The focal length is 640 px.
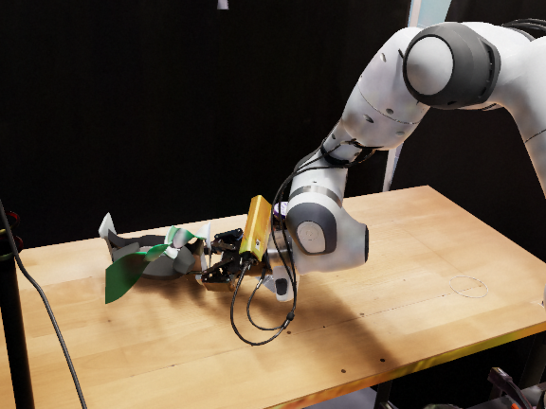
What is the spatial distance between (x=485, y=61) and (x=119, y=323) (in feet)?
2.519

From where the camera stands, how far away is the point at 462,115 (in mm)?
1748

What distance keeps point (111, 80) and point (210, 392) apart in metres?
0.828

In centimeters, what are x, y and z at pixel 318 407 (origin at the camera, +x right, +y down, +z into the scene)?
(15.7, 69.6, 218.0)

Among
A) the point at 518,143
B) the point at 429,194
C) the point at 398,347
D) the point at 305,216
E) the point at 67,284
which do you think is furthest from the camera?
the point at 429,194

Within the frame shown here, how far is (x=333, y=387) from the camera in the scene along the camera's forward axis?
3.440 feet

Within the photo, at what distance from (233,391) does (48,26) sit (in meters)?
0.892

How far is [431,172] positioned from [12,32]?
1.139 metres

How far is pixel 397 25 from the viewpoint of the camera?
179.1 cm

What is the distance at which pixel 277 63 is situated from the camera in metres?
1.720

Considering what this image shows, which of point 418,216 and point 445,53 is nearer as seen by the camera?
point 445,53

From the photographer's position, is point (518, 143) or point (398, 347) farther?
point (518, 143)

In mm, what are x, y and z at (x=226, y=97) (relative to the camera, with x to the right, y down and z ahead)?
(-126, -287, 1721)

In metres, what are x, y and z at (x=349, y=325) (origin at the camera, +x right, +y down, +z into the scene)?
(0.144, 0.227, 1.197)

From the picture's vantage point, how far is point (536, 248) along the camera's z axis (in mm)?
1597

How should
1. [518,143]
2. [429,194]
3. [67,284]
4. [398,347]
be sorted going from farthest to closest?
[429,194], [518,143], [67,284], [398,347]

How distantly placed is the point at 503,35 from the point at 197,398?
68.8cm

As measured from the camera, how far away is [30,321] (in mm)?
1136

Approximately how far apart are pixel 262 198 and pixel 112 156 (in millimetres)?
603

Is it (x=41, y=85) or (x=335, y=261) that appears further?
(x=41, y=85)

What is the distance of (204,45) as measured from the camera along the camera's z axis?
5.025ft

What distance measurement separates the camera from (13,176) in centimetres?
154.0

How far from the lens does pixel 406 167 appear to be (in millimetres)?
1900
